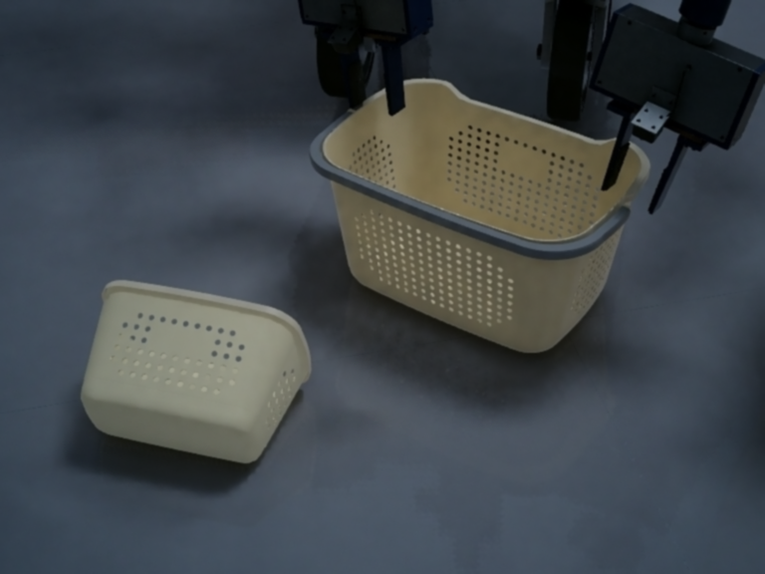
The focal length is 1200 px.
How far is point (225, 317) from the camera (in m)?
1.18
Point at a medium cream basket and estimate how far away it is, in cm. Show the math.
Location: (451, 247)
Endpoints: (312, 142), (612, 262)
Apparent size = √((612 − 312)² + (262 − 142)²) = 323 px
True size ≈ 35.1 cm
Distance from the camera = focal length × true size ÷ apparent size = 1200 × 35.1 ÷ 323 = 130.4 cm
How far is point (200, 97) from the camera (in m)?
1.76
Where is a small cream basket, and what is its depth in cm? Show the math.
Location: (117, 406)
Endpoints: (91, 350), (295, 393)
Apparent size = √((295 − 91)² + (393 − 350)²) = 208 px
True size ≈ 20.6 cm
Distance from the camera = focal length × true size ÷ apparent size = 1200 × 20.6 ÷ 208 = 118.8 cm
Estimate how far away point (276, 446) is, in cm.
122.0
